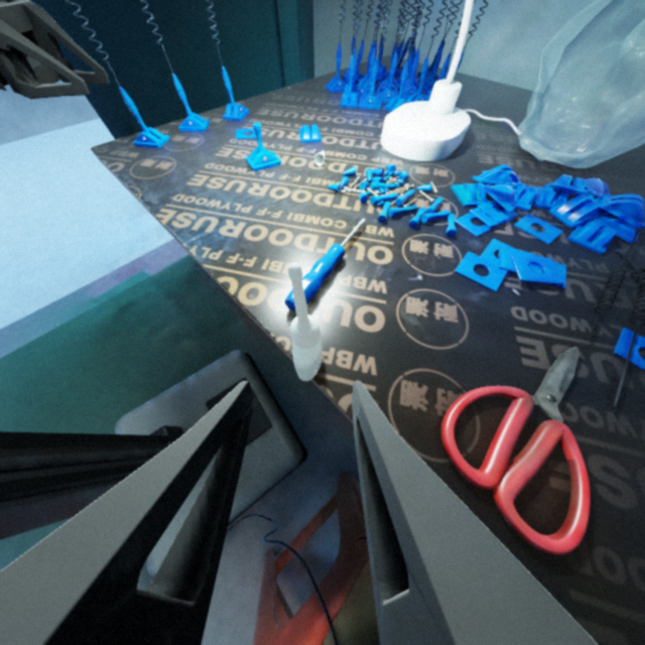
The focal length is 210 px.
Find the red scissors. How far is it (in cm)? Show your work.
Pixel: (514, 471)
Endpoints: (450, 459), (579, 449)
Size in pixels = √((579 - 450)² + (459 - 449)²) = 129 px
Real size ≈ 8.4 cm
Distance from the camera = focal length · real size / size in pixels = 210 · 8.4 / 129 = 13.7 cm
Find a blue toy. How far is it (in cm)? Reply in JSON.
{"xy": [194, 124], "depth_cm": 36.5}
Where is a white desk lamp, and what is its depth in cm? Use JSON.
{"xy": [436, 128], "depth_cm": 31.9}
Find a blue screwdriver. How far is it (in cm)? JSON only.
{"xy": [315, 275], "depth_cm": 19.3}
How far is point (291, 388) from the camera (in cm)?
95.1
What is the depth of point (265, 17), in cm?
50.1
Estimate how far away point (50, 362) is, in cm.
100.3
